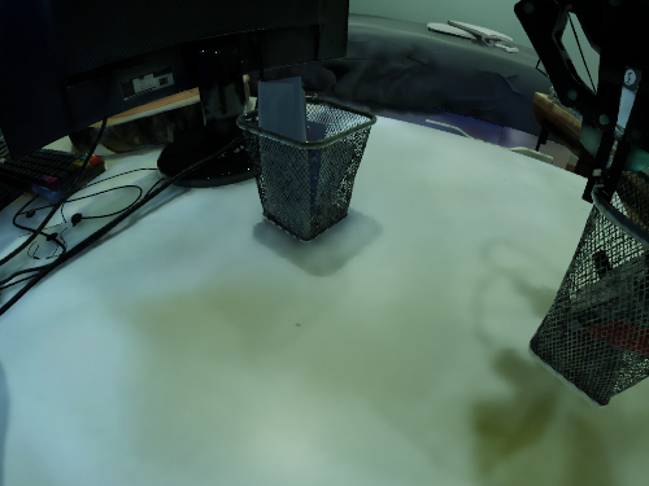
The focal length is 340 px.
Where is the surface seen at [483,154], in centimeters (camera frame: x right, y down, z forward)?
(25.6, -14.4, 50.1)

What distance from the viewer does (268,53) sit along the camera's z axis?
0.455 metres

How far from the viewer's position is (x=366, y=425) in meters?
0.193

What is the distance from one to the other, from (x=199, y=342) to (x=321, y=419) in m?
0.107

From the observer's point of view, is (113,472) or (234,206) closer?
(113,472)

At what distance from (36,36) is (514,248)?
54.7 cm

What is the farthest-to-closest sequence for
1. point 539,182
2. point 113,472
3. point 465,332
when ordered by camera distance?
point 539,182, point 465,332, point 113,472

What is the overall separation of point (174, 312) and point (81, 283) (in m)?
0.119

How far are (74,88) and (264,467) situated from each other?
0.407 meters

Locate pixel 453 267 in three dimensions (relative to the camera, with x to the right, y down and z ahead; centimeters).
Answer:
(12.0, 2.2, 30.3)

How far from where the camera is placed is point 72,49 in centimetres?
24.4

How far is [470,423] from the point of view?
0.191 meters

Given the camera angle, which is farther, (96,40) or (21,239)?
(21,239)

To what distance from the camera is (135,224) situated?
0.345 meters

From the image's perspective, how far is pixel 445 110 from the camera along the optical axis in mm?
1635

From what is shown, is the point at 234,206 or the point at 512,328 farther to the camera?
the point at 234,206

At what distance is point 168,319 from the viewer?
0.825 feet

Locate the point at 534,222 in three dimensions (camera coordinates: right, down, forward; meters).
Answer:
(0.256, -0.027, 0.365)

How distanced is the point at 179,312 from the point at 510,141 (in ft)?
5.916

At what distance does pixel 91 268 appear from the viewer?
29.0cm

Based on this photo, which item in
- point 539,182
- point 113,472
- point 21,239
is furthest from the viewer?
point 539,182

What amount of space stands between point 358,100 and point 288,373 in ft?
5.983

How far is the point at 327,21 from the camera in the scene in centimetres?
48.3
